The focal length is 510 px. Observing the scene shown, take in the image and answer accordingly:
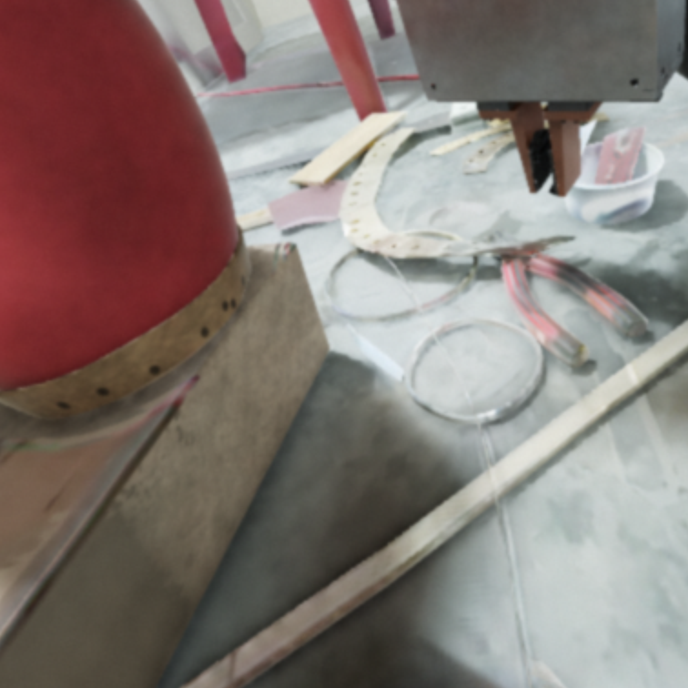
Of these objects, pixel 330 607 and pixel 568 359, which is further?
pixel 568 359

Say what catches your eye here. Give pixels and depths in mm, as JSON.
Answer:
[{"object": "red handled pliers", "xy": [579, 279], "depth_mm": 350}, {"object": "thin wooden stick", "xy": [343, 590], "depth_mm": 268}, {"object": "small red drum", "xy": [46, 95], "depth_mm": 185}, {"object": "light wooden strip", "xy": [368, 137], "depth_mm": 695}]

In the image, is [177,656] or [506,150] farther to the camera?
[506,150]

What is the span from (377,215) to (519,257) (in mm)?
194

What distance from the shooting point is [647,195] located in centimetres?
38.6

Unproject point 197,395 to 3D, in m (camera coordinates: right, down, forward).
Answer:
(-0.072, 0.022, 0.270)

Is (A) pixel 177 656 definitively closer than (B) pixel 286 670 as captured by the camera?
No

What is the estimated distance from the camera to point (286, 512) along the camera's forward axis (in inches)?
12.57

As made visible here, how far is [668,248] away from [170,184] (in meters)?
0.35

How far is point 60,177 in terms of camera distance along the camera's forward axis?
19.6cm

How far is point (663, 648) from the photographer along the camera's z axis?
0.21 m

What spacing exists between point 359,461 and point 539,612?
12.5 cm

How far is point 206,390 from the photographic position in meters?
0.28

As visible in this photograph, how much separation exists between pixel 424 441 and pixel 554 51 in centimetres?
23.2

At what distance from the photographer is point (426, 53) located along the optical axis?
287mm

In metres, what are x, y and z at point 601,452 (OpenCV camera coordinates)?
(0.139, 0.055, 0.275)

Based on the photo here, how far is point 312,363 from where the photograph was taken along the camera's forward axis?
38.2 centimetres

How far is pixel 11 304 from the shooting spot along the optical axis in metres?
0.21
